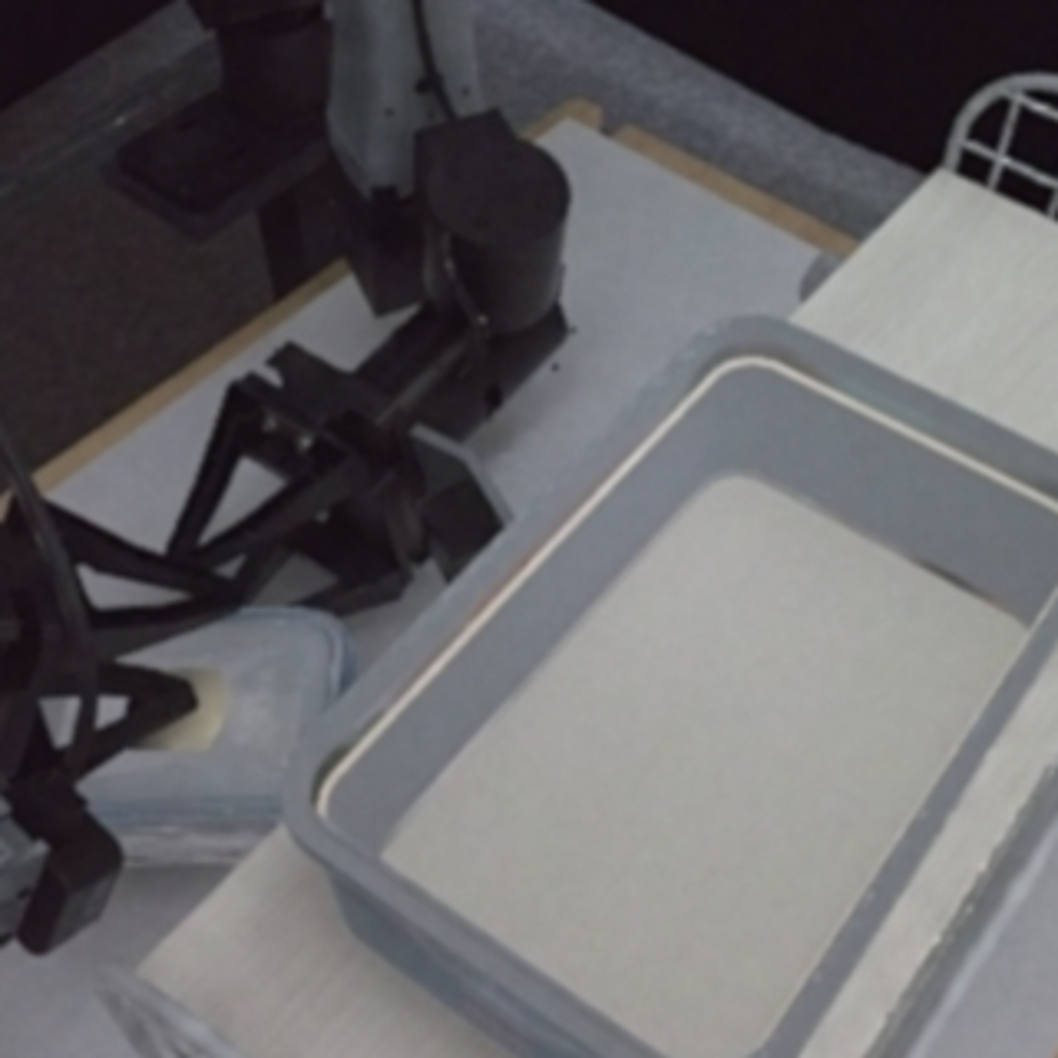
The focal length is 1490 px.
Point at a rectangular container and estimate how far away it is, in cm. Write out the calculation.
Pixel: (689, 702)
Edge pixels: (462, 1020), (914, 384)
Span in the image = √((914 - 462)² + (1020 - 384)²) = 780 px
True span ≈ 19.7 cm
Distance = focal length · true span / span in the image = 1490 · 19.7 / 780 = 37.6 cm
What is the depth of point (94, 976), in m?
0.314
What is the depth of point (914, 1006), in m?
0.555
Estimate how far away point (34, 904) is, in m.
0.456
